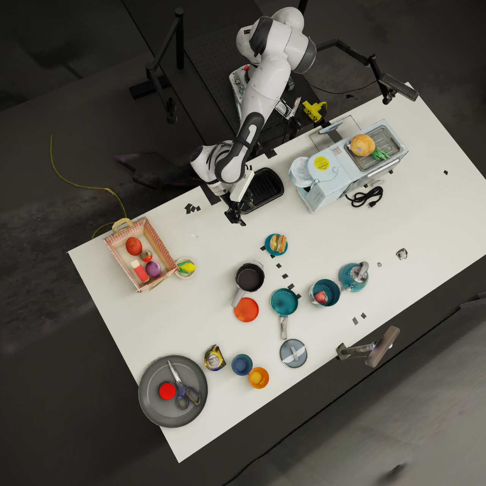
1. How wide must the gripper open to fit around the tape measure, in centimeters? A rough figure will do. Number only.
7
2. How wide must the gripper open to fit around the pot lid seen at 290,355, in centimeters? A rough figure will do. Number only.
11
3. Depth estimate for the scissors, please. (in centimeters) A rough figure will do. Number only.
159
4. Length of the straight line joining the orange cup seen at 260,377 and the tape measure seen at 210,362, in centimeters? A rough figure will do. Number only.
21
